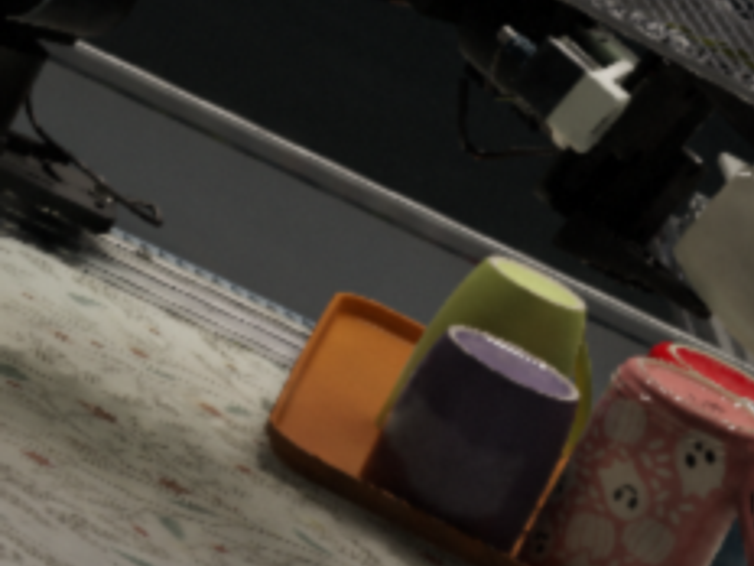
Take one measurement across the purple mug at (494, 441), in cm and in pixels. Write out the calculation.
Real span ~ 8.5 cm
Edge pixels: (400, 394), (553, 471)
Apparent span = sqrt((553 - 400)**2 + (471 - 394)**2) = 171 px
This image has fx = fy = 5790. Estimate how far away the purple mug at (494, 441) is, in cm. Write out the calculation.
Distance = focal length * real span / apparent span = 5790 * 8.5 / 171 = 287.8 cm
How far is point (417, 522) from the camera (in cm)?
284.1
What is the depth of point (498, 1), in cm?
284.1
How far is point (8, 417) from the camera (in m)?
2.693
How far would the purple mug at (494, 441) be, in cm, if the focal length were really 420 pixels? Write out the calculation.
Distance = focal length * real span / apparent span = 420 * 8.5 / 171 = 20.9 cm
